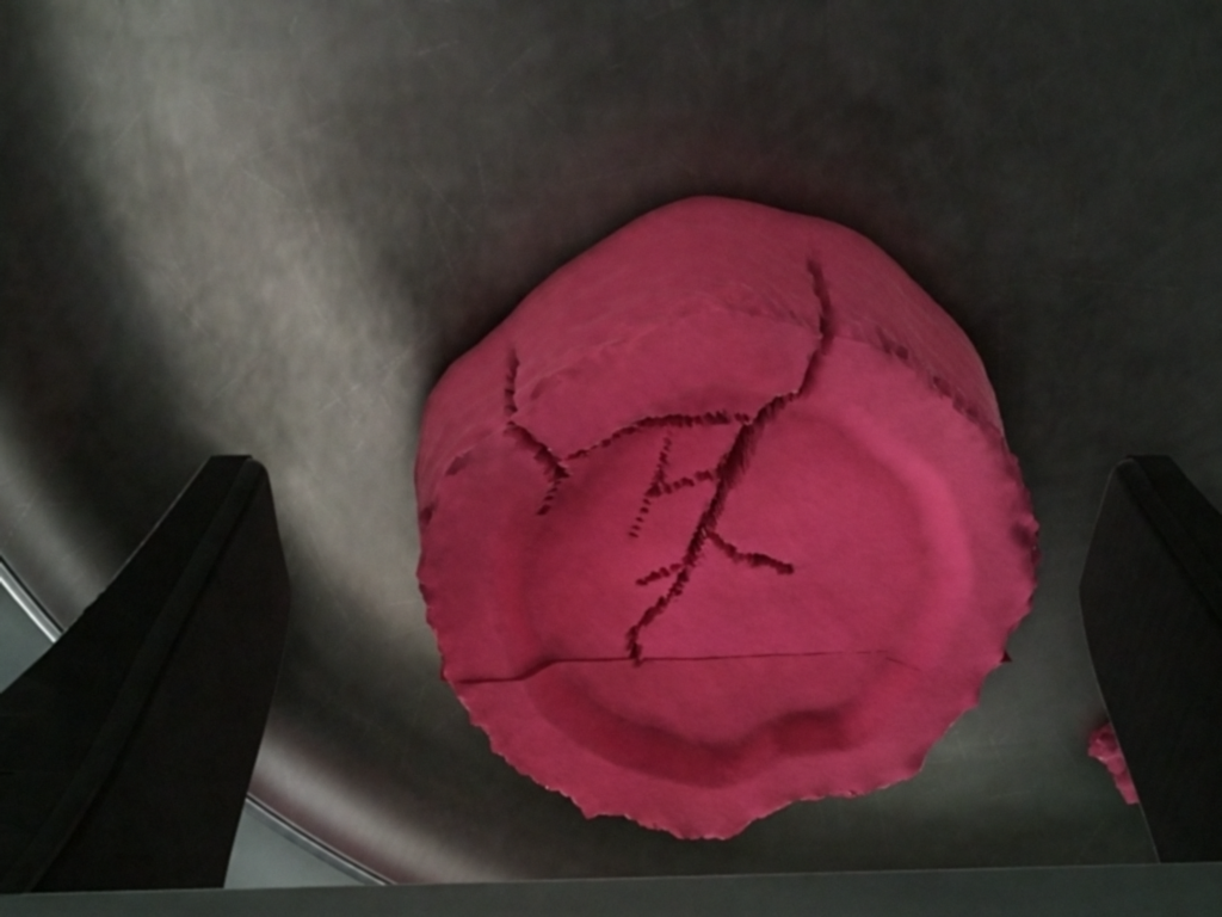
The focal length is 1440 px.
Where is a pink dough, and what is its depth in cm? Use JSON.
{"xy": [722, 769], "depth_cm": 16.6}
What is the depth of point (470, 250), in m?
0.165
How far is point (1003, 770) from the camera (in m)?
0.199
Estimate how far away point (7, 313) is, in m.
0.162
